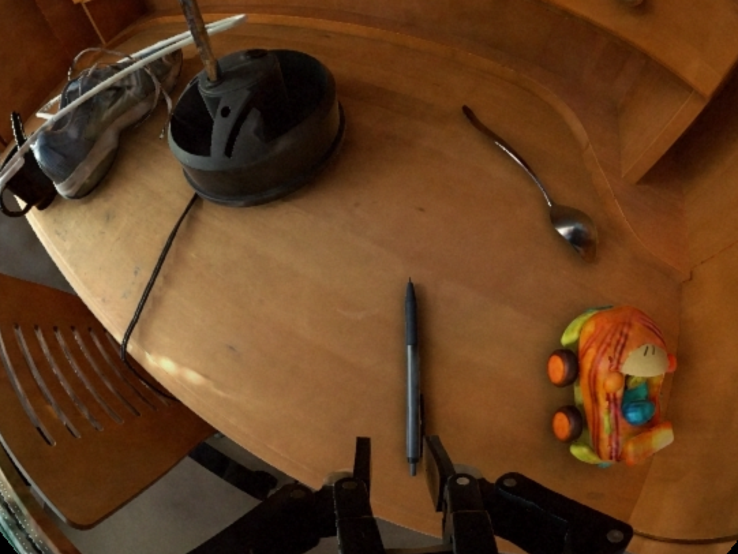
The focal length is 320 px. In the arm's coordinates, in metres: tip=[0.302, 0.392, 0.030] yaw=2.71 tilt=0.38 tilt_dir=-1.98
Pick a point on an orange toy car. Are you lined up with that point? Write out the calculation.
Orange toy car: at (610, 344)
Going straight down, the gripper lands at: (391, 433)
Offset right in the image: about 0.141 m
Offset up in the image: about 0.045 m
Image right, in the arm's axes = (cos(yaw), sin(yaw)) = (cos(2.71), sin(2.71)) = (-0.908, 0.418)
Image up, in the arm's axes = (-sin(yaw), cos(yaw)) = (-0.418, -0.908)
Move = offset right * image right + offset up * image up = 0.141 * (-0.908, 0.418) + 0.045 * (-0.418, -0.908) = (-0.147, 0.018) m
Goal = tip + move = (0.302, 0.392) + (-0.147, 0.018) = (0.155, 0.410) m
Distance to move = sqrt((-0.147)^2 + 0.018^2) = 0.148 m
Lined up (within 0.02 m)? 0.148 >= 0.02, so no
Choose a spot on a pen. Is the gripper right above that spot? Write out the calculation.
Pen: at (412, 351)
Going straight down, the gripper lands at: (391, 433)
Offset right in the image: about 0.014 m
Offset up in the image: about 0.057 m
Image right, in the arm's axes = (cos(yaw), sin(yaw)) = (cos(2.71), sin(2.71)) = (-0.908, 0.418)
Image up, in the arm's axes = (-sin(yaw), cos(yaw)) = (-0.418, -0.908)
Move = offset right * image right + offset up * image up = 0.014 * (-0.908, 0.418) + 0.057 * (-0.418, -0.908) = (-0.037, -0.046) m
Goal = tip + move = (0.302, 0.392) + (-0.037, -0.046) = (0.265, 0.346) m
Distance to move = sqrt((-0.037)^2 + (-0.046)^2) = 0.059 m
Lined up (within 0.02 m)? 0.059 >= 0.02, so no
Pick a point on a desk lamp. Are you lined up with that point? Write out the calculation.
Desk lamp: at (274, 100)
Going straight down, the gripper lands at: (391, 433)
Offset right in the image: about -0.093 m
Offset up in the image: about 0.246 m
Image right, in the arm's axes = (cos(yaw), sin(yaw)) = (cos(2.71), sin(2.71)) = (-0.908, 0.418)
Image up, in the arm's axes = (-sin(yaw), cos(yaw)) = (-0.418, -0.908)
Move = offset right * image right + offset up * image up = -0.093 * (-0.908, 0.418) + 0.246 * (-0.418, -0.908) = (-0.018, -0.262) m
Goal = tip + move = (0.302, 0.392) + (-0.018, -0.262) = (0.284, 0.130) m
Distance to move = sqrt((-0.018)^2 + (-0.262)^2) = 0.263 m
Lined up (within 0.02 m)? 0.263 >= 0.02, so no
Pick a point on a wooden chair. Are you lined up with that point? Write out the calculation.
Wooden chair: at (104, 475)
Going straight down, the gripper lands at: (391, 433)
Offset right in the image: about -0.286 m
Offset up in the image: about -0.100 m
Image right, in the arm's axes = (cos(yaw), sin(yaw)) = (cos(2.71), sin(2.71)) = (-0.908, 0.418)
Image up, in the arm's axes = (-sin(yaw), cos(yaw)) = (-0.418, -0.908)
Move = offset right * image right + offset up * image up = -0.286 * (-0.908, 0.418) + (-0.100) * (-0.418, -0.908) = (0.301, -0.029) m
Goal = tip + move = (0.302, 0.392) + (0.301, -0.029) = (0.603, 0.363) m
Distance to move = sqrt(0.301^2 + (-0.029)^2) = 0.302 m
Lined up (within 0.02 m)? 0.302 >= 0.02, so no
